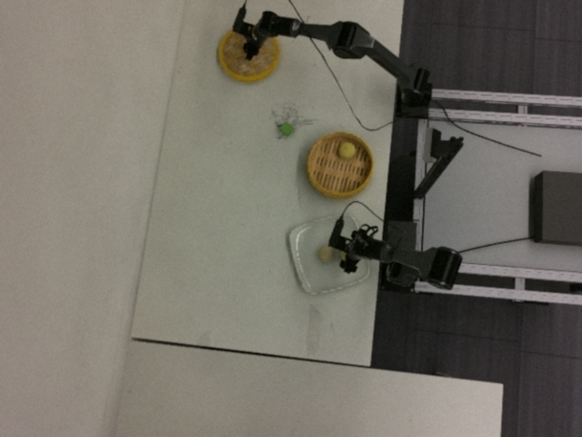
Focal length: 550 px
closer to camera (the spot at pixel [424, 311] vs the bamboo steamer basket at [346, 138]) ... The bamboo steamer basket at [346, 138].
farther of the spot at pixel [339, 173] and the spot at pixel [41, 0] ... The spot at pixel [339, 173].
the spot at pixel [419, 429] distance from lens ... 172 cm.
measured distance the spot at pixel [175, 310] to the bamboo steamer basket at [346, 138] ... 81 cm.
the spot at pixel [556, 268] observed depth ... 182 cm.
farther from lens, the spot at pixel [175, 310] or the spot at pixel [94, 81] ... The spot at pixel [175, 310].
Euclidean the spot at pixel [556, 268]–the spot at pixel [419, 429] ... 69 cm.
